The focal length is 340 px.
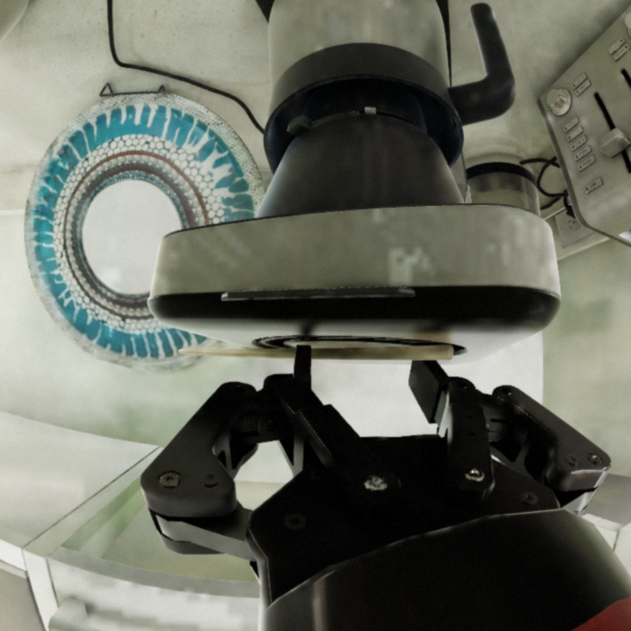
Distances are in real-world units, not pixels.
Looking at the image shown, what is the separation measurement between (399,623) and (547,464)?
0.089 m

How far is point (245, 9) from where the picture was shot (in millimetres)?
250

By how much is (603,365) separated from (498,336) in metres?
0.594

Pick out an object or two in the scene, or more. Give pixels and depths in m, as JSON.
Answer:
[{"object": "black power cord", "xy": [109, 3], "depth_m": 0.184}, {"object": "wooden stick", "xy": [412, 354], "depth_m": 0.142}]

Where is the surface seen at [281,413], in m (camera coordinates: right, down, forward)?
(-0.012, 0.035, 0.117)

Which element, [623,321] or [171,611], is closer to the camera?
[171,611]

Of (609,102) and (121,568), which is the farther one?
(609,102)

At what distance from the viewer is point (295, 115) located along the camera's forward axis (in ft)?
0.682

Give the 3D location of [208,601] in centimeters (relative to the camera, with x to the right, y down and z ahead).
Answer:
(-6.3, 16.6, 14.1)

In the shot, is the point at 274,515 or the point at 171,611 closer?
the point at 274,515

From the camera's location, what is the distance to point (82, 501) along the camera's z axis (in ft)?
0.729

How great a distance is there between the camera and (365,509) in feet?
0.217

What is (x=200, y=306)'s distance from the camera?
119 mm

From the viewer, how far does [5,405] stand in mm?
436

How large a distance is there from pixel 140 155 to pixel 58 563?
478 mm

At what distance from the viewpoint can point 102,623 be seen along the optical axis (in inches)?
4.82

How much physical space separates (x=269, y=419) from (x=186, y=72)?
0.442m

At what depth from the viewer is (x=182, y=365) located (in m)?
0.503
